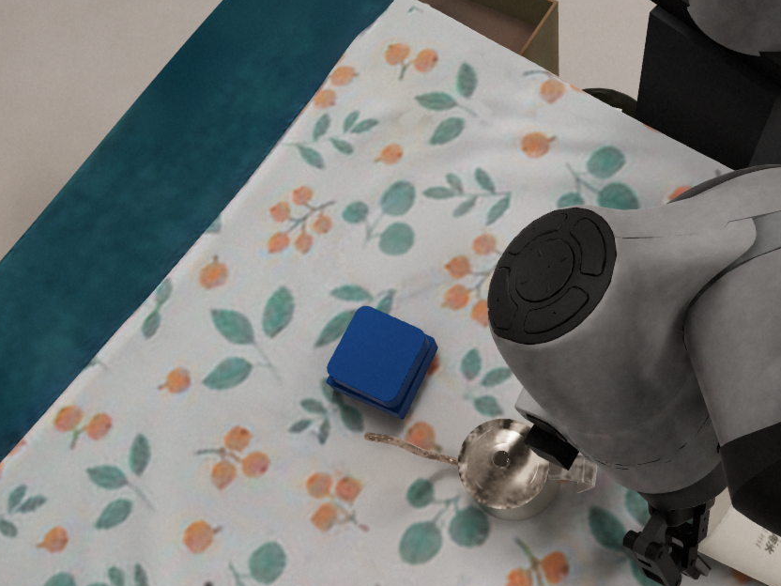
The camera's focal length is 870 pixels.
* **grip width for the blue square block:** 3.0 inches
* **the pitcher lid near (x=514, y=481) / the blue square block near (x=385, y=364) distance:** 5.7 inches
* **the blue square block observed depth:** 27.0 inches
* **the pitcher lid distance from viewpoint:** 24.1 inches
